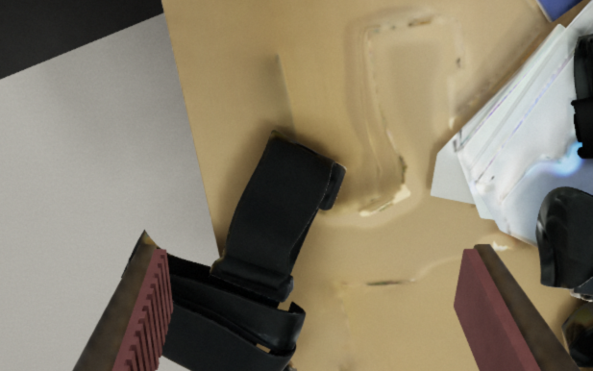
camera to pixel <487, 109> distance pls
Tell me briefly. Answer: Estimated at 28.9 cm.
In this picture, how far from the camera is the black strap at <249, 266>? Answer in a sentence. Answer: Its depth is about 30.2 cm.
Give me the range from the camera to the white flat sheets at <474, 170>. Tell me briefly. Answer: 29.9 cm.
Which one is deeper in the image, pixel <63, 37> or pixel <171, 61>? Answer in a sentence. Answer: Pixel <171, 61> is further away.
Find out if pixel <129, 75> is farther than 240 cm from the camera
Write 1 for yes and 0 for no. Answer: 0
How far is pixel <574, 156> to the white flat sheets at <474, 170>? Tell me briefly. Answer: About 4.8 cm apart.
How far apart, point to point, are pixel <129, 75> and the black strap at <249, 266>? Tell me briefly. Answer: 82.4 cm or so.
Find out if pixel <456, 277> is farther than 20 cm from the camera
Write 1 for yes and 0 for no. Answer: 1
